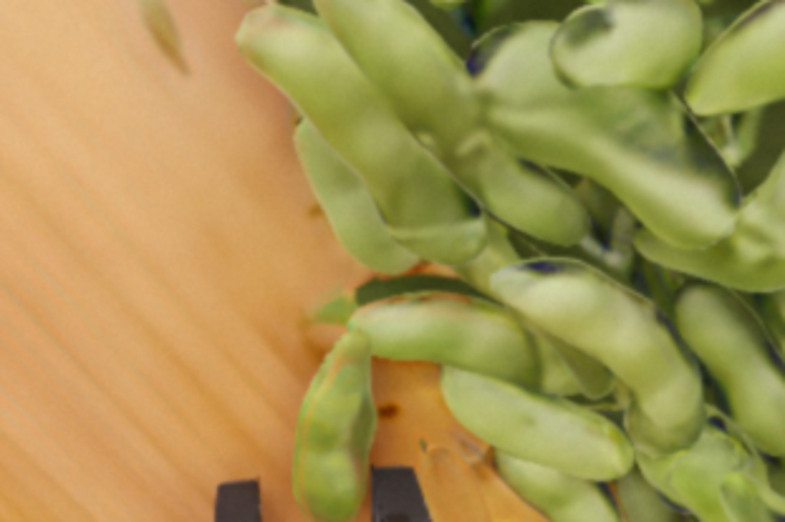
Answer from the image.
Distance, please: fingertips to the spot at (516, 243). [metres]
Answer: 0.067 m.
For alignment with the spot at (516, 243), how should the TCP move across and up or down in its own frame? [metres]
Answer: 0.038 m to the right, 0.055 m up.
